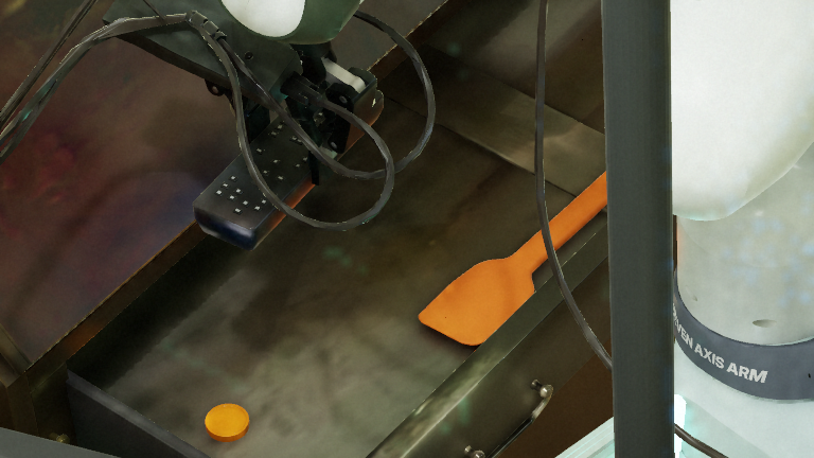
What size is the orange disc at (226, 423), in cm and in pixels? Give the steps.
True size ≈ 3.1 cm
Edges: (205, 423), (249, 423)
Size in the image = 249 - 205 = 44 px
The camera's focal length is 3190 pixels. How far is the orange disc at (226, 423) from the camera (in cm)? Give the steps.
Depth = focal length · true size / size in the image = 3190 · 3.1 / 44 = 224.8 cm
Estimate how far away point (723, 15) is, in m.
1.733
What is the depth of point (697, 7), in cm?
174.2
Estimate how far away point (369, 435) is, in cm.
228.4
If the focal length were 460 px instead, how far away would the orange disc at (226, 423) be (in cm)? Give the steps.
Depth = focal length · true size / size in the image = 460 · 3.1 / 44 = 32.4 cm
